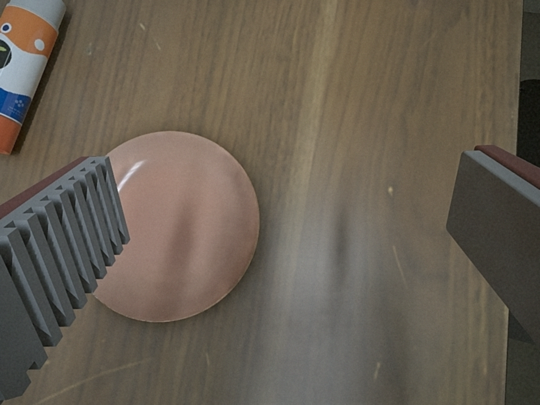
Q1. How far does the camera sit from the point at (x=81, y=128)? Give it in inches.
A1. The estimated depth of the point at (x=81, y=128) from the camera is 8.2 inches.

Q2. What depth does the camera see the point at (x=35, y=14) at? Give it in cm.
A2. Along the camera's viewing axis, the point at (x=35, y=14) is 19.8 centimeters out.

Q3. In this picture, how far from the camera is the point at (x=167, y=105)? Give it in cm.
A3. From the viewpoint of this photo, the point at (x=167, y=105) is 20.9 centimeters away.

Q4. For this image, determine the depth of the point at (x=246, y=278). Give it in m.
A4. In camera coordinates, the point at (x=246, y=278) has a depth of 0.188 meters.

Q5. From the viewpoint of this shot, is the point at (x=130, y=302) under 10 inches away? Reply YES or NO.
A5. YES

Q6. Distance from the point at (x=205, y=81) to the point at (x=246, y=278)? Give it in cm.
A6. The real-world distance between the point at (x=246, y=278) and the point at (x=205, y=81) is approximately 11.7 centimeters.

